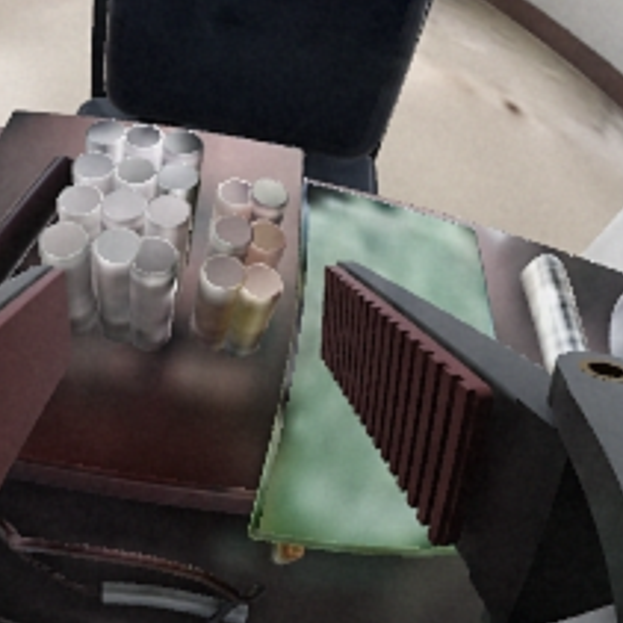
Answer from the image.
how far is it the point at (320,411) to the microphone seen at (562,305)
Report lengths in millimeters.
168 mm
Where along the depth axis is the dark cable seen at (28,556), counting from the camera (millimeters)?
166 mm
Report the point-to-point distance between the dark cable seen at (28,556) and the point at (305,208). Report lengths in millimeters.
185 mm
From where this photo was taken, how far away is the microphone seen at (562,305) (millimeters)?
279 mm
